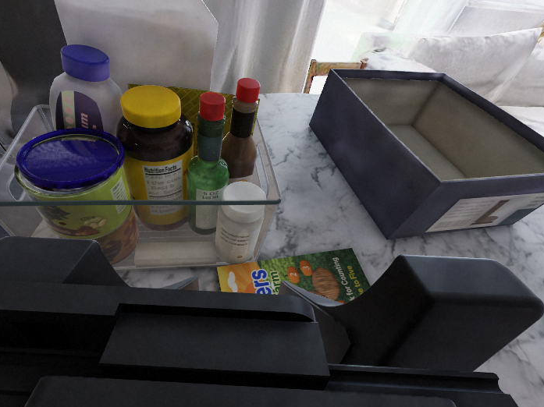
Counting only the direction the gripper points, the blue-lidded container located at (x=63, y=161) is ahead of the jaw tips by 11.1 cm.
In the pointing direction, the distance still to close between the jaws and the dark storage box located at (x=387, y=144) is 27.5 cm.
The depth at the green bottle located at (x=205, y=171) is 28.6 cm.
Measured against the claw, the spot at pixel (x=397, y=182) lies right.
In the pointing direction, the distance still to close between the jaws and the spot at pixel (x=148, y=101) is 16.4 cm.
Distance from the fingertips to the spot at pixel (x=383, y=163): 34.0 cm.
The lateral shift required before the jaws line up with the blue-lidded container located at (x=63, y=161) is 15.9 cm left.
